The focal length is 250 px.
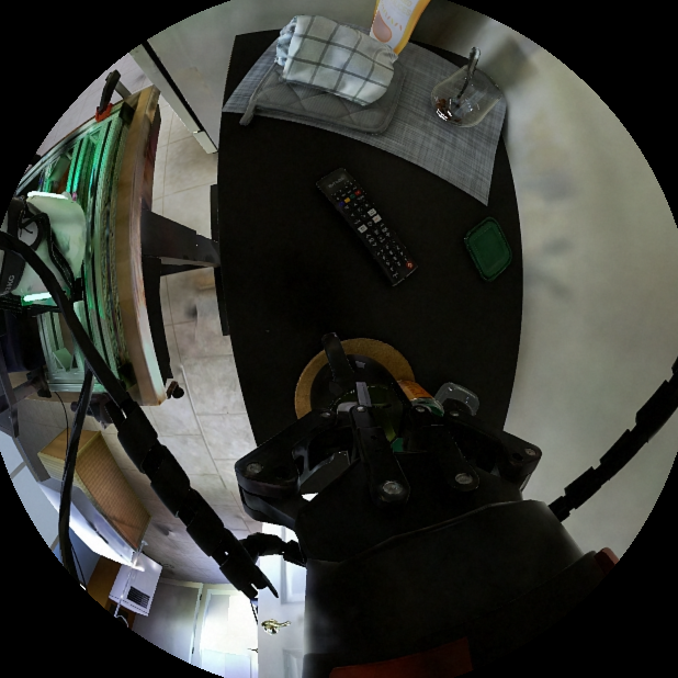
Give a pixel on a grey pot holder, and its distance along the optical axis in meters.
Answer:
(302, 106), 0.233 meters

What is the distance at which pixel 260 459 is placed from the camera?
7.8 cm

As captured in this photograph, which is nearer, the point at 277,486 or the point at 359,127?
the point at 277,486

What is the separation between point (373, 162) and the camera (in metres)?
0.279

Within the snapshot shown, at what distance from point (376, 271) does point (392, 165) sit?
16.3cm

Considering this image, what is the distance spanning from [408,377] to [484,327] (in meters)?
0.162

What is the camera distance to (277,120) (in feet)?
0.796

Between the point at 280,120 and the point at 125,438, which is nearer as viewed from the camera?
the point at 125,438

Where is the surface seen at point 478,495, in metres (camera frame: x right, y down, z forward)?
(0.048, 0.054, 0.063)

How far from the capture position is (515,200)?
1.046 ft

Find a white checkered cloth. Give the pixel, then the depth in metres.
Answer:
(338,61), 0.180 metres

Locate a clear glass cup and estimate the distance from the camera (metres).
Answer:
[467, 103], 0.195 metres

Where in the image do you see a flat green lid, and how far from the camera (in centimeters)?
(488, 239), 32.4 centimeters

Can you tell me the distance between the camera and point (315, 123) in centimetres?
25.0

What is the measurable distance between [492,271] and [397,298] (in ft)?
0.577

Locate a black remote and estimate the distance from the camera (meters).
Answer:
[362,225], 0.278 meters

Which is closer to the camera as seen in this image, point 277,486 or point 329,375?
point 277,486

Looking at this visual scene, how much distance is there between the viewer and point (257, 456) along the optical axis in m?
0.079

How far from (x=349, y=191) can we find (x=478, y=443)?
0.954 ft

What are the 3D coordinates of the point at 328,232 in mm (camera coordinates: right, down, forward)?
(-13, -138, 296)

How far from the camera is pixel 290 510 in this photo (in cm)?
6.6

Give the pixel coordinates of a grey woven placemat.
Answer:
[472,169]

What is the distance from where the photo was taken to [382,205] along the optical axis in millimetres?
297
